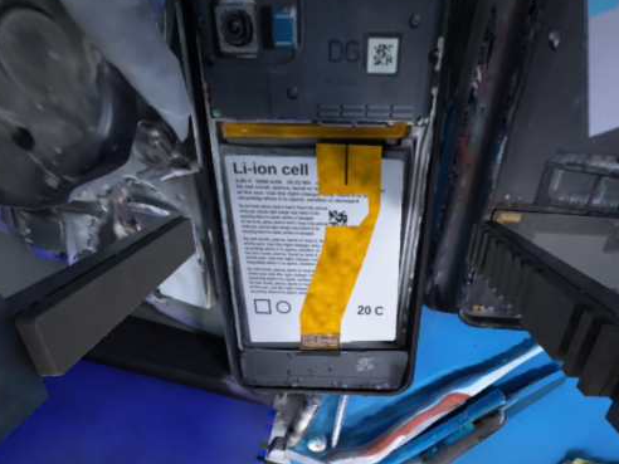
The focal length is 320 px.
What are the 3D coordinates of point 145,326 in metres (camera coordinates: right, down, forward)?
(-0.086, 0.052, 0.172)

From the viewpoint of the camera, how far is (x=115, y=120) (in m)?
0.102

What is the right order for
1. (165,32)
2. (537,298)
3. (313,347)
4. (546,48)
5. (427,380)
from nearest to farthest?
(537,298) → (546,48) → (165,32) → (313,347) → (427,380)

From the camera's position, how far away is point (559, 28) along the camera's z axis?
3.60 inches

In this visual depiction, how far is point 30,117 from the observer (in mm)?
102

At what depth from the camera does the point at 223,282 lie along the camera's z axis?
13.5 centimetres

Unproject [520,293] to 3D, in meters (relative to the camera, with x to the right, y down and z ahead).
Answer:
(0.045, 0.014, 0.064)

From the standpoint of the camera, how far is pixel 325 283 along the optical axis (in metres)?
0.126

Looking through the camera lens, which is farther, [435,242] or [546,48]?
[435,242]

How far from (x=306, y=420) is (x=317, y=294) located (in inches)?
3.87

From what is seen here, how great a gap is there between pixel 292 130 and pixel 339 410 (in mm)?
154

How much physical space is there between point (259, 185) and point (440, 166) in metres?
0.069

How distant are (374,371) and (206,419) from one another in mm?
79

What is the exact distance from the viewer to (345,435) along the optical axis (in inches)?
7.69

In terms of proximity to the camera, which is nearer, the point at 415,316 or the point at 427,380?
the point at 415,316

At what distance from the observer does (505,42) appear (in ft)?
0.310

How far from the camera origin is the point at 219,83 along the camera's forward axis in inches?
4.18
